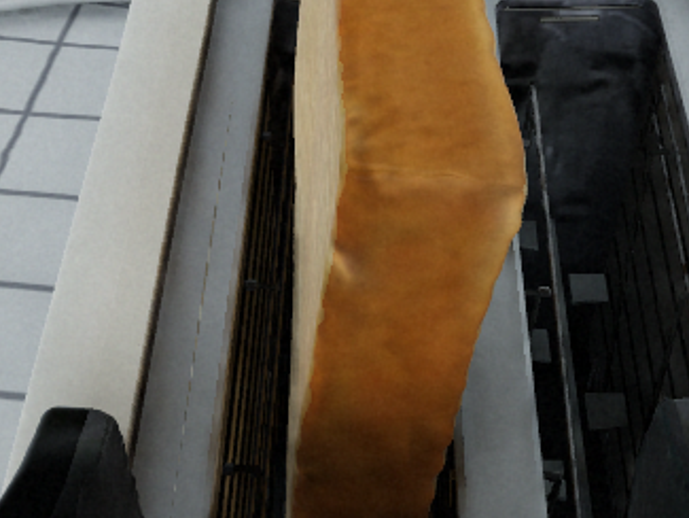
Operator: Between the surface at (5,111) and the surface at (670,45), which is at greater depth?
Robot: surface at (5,111)
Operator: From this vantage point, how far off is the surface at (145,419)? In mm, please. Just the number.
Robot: 157
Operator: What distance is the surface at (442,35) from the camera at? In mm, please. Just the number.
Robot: 122
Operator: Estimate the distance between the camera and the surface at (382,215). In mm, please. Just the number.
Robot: 109
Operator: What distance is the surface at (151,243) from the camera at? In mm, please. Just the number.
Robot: 172
